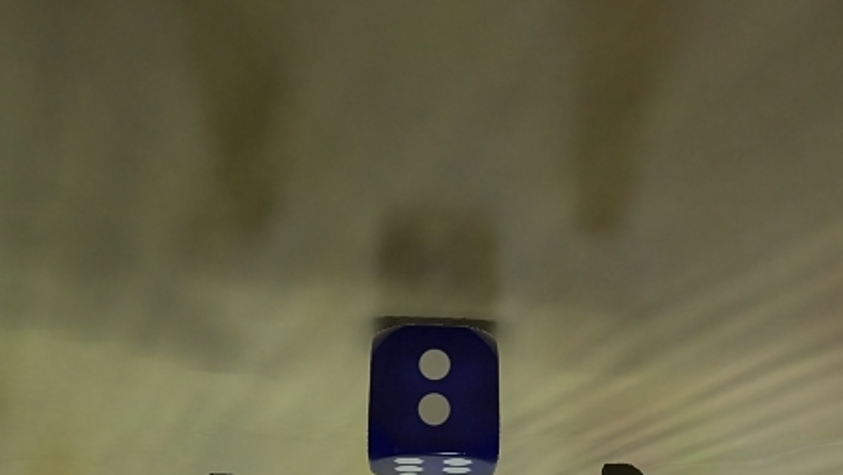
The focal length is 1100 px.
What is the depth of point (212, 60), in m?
0.066
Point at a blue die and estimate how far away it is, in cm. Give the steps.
Position in the image: (451, 386)
Opposite edges: (368, 403), (499, 403)
Span in pixels = 499 − 368 = 131 px
Real span ≈ 1.2 cm
Depth = focal length × real span ÷ span in pixels = 1100 × 1.2 ÷ 131 = 10.1 cm
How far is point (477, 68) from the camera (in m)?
0.066
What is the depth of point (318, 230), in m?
0.087
